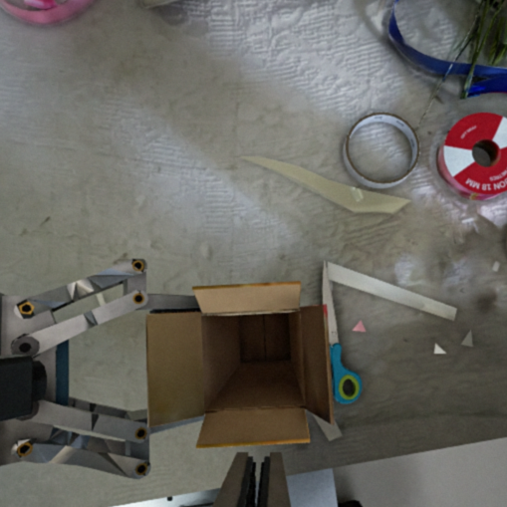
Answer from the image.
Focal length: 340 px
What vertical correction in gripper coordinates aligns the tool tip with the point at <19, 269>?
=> 112 mm up
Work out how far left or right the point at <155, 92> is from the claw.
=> 134 mm left
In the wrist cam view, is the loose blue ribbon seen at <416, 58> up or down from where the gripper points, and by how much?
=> 349 mm up
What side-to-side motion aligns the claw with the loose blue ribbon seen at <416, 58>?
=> 163 mm right
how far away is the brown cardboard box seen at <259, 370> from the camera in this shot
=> 304 mm
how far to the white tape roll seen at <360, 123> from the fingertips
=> 370 mm
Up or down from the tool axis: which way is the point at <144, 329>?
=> up
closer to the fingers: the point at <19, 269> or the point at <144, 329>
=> the point at <144, 329>
